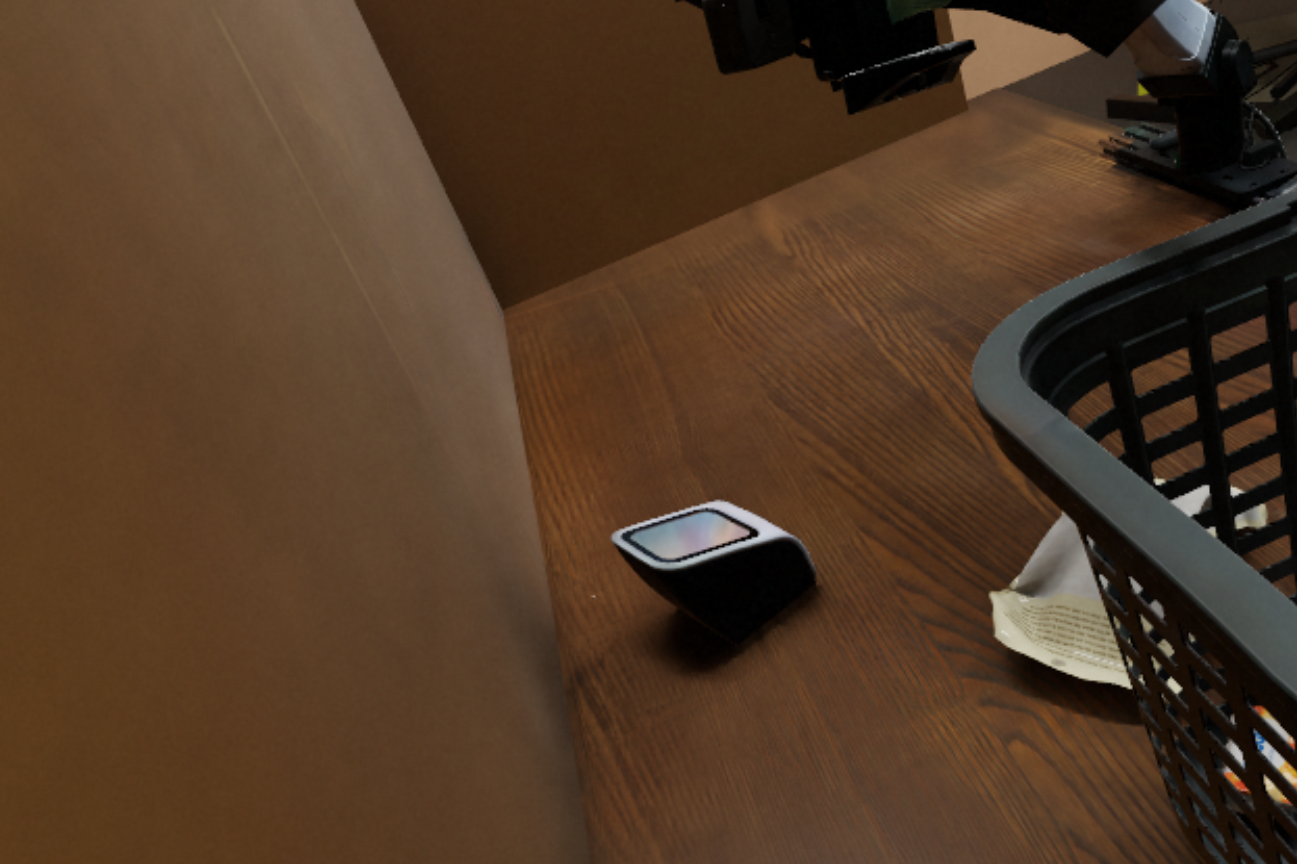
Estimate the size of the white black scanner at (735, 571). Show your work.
True size ≈ 11.6 cm
Endpoints: (655, 518), (786, 605)
Size in the image = √((786 - 655)² + (605 - 518)²) = 157 px
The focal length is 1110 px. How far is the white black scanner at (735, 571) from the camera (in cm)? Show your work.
Distance from the camera = focal length · true size / size in the image = 1110 · 11.6 / 157 = 82.0 cm
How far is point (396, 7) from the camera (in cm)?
135.8
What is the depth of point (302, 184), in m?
0.65
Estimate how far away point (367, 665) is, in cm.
43.1
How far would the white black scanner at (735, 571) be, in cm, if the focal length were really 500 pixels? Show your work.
Distance from the camera = focal length · true size / size in the image = 500 · 11.6 / 157 = 36.9 cm
